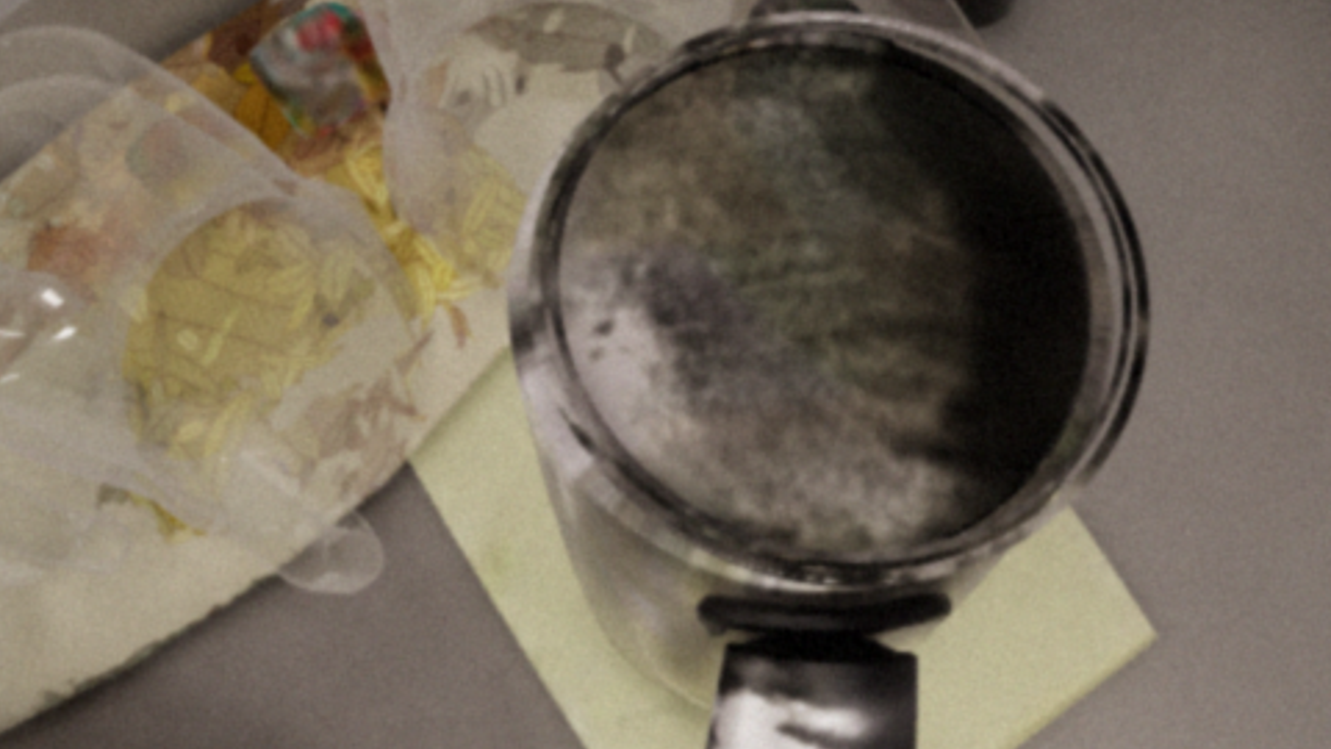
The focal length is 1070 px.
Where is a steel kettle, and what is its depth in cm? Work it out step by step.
Position in the image: (741, 389)
Edges: (510, 347), (987, 575)
Size in the image = √((987 - 510)² + (575 - 347)²) = 529 px
True size ≈ 9.5 cm
Depth = focal length × true size / size in the image = 1070 × 9.5 / 529 = 19.2 cm
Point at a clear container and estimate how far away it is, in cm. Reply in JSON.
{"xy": [95, 353], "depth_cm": 21.4}
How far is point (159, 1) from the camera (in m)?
0.421
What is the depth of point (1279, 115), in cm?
45.3
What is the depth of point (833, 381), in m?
0.181
